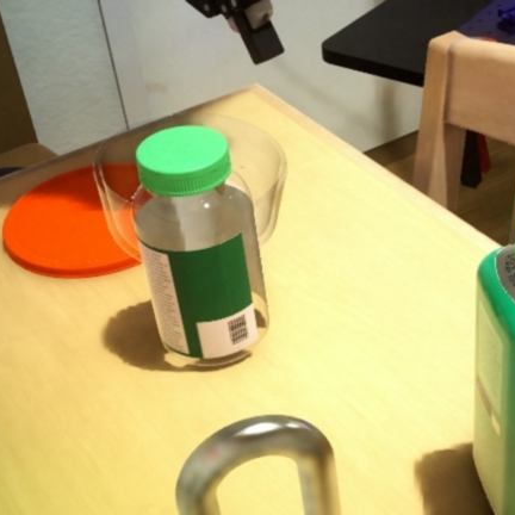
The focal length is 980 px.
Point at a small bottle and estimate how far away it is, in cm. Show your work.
Position in the image: (218, 278)
Edge pixels: (146, 279), (262, 261)
Apparent size = √((262 − 146)² + (279 − 261)²) = 117 px
Actual size ≈ 7.8 cm
Distance = focal length × actual size / apparent size = 980 × 7.8 / 117 = 65.3 cm
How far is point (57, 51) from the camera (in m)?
1.69
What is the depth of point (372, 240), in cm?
80.4
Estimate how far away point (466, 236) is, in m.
0.80
